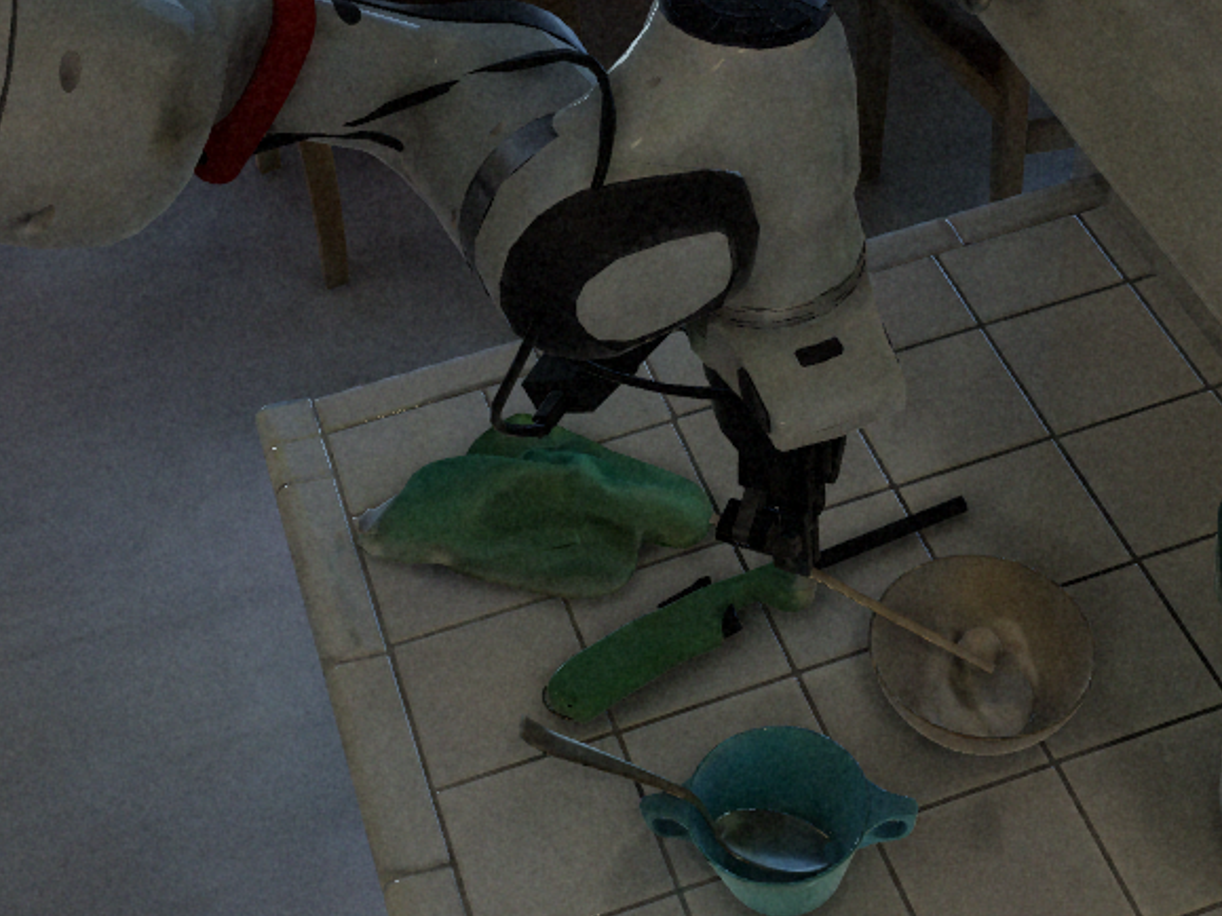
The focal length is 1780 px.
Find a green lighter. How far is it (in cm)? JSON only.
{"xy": [705, 608], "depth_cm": 106.6}
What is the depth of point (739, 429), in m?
0.87
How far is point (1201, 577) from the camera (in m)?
1.08
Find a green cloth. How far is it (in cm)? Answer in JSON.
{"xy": [577, 499], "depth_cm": 112.2}
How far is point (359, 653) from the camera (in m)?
1.09
